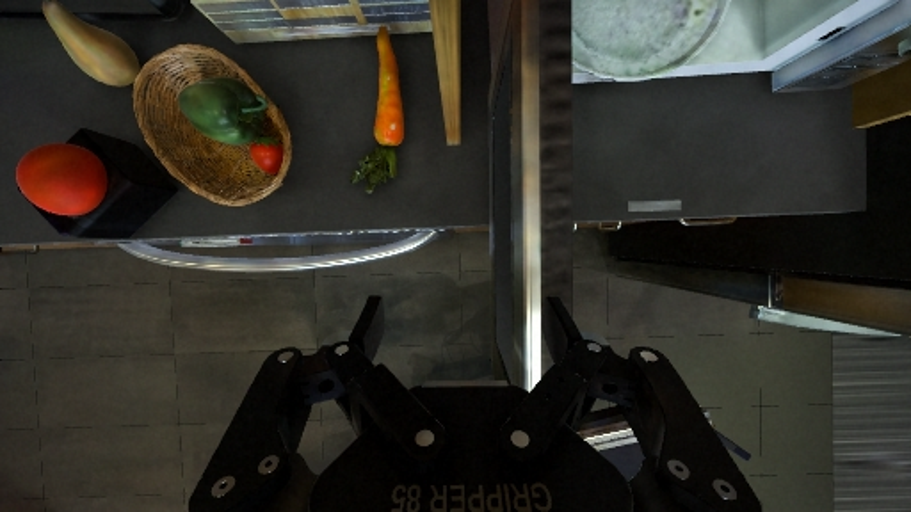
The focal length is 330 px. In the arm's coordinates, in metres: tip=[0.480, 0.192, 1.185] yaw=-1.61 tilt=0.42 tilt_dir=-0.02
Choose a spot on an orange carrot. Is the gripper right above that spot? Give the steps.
Orange carrot: pixel (390, 120)
Going straight down, the gripper lands at: (459, 253)
Offset right in the picture ≈ -0.094 m
Offset up in the picture ≈ 0.198 m
Picture right, in the arm's axes = (cos(yaw), sin(yaw)) = (cos(-1.61), sin(-1.61)) = (-0.039, -0.999)
Picture up, in the arm's axes = (-sin(yaw), cos(yaw)) = (0.999, -0.039)
Move = offset right × picture right + offset up × picture up = -0.094 × (-0.039, -0.999) + 0.198 × (0.999, -0.039) = (0.201, 0.086) m
Target = tip + move = (0.480, 0.192) + (0.201, 0.086) = (0.681, 0.278) m
Distance to move = √(0.201² + 0.086²) = 0.219 m
Lined up (within 0.02 m)? 0.219 ≥ 0.02, so no
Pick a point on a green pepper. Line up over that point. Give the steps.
Green pepper: pixel (219, 109)
Going straight down, the gripper lands at: (459, 253)
Offset right in the picture ≈ -0.291 m
Offset up in the picture ≈ 0.194 m
Picture right, in the arm's axes = (cos(yaw), sin(yaw)) = (cos(-1.61), sin(-1.61)) = (-0.039, -0.999)
Picture up, in the arm's axes = (-sin(yaw), cos(yaw)) = (0.999, -0.039)
Move = offset right × picture right + offset up × picture up = -0.291 × (-0.039, -0.999) + 0.194 × (0.999, -0.039) = (0.205, 0.283) m
Target = tip + move = (0.480, 0.192) + (0.205, 0.283) = (0.685, 0.475) m
Distance to move = √(0.205² + 0.283²) = 0.349 m
Lined up to begin with (within 0.02 m)? 0.349 ≥ 0.02, so no
